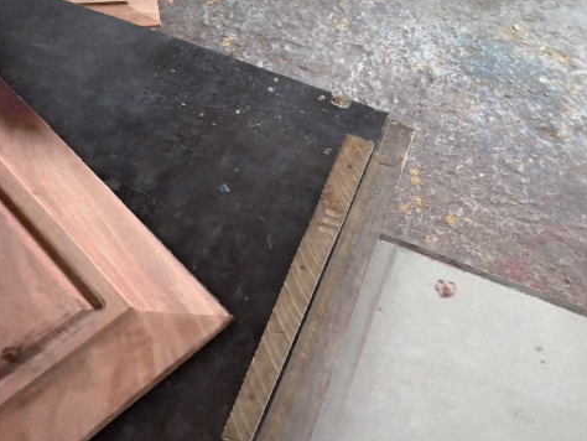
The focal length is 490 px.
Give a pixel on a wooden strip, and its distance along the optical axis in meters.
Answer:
[312,253], 0.341 meters

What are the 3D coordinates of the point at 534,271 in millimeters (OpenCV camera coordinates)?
(321, 68, 611)

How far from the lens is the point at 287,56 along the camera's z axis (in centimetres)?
82.9

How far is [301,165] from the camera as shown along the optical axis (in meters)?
0.391

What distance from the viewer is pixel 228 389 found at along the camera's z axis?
30.4cm

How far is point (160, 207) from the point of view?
0.369m

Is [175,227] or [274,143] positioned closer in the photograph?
[175,227]

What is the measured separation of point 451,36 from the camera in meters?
0.886

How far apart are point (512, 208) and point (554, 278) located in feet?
0.383

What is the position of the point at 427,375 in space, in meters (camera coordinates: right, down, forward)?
(0.098, 0.113, 0.337)

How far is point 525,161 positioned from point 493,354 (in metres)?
0.471

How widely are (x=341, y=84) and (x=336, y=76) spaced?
0.83 inches

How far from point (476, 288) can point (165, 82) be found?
30.6 centimetres

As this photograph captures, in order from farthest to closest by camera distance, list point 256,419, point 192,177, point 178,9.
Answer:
point 178,9
point 192,177
point 256,419

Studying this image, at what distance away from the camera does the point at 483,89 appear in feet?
2.656

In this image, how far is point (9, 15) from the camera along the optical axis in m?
0.461

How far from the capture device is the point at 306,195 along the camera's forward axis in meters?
0.377

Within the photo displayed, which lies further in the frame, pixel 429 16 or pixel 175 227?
pixel 429 16
